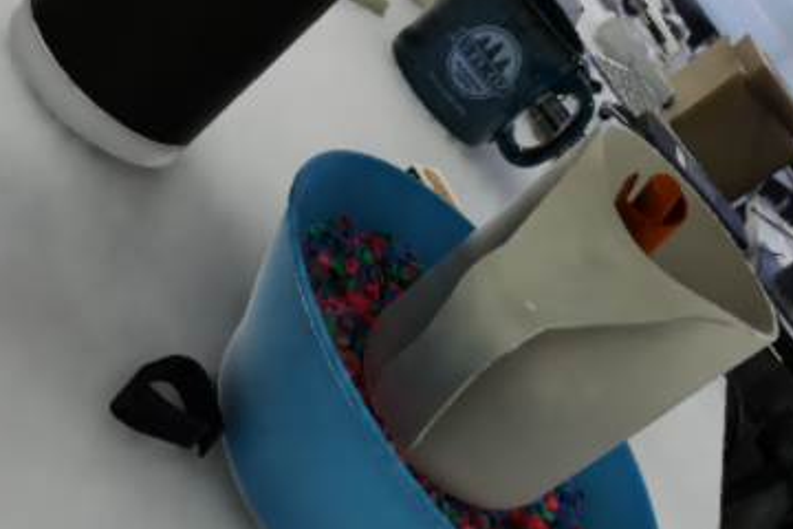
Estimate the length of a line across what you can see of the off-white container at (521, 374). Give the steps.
True span ≈ 12.6 cm
Edges: (414, 467), (711, 210)
Span in the image = sqrt((711 - 414)^2 + (467 - 210)^2) = 393 px
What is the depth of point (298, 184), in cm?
29.9
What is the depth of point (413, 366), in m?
0.284
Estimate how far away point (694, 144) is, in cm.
164.5
